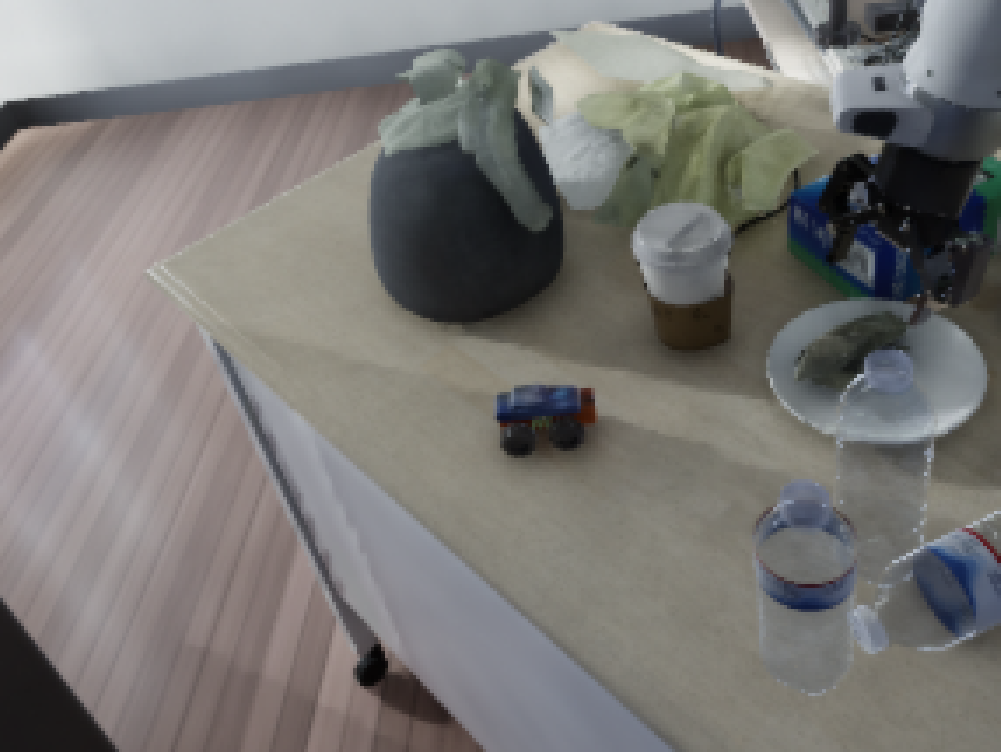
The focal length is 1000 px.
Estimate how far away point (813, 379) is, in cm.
88.7
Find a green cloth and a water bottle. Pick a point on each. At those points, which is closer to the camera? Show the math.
Green cloth: at (726, 176), depth ~ 111.7 cm
Water bottle: at (796, 624), depth ~ 62.7 cm
Comparison: 62.7 < 111.7
Answer: water bottle
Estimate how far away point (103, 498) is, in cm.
220.7
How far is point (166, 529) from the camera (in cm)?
210.4
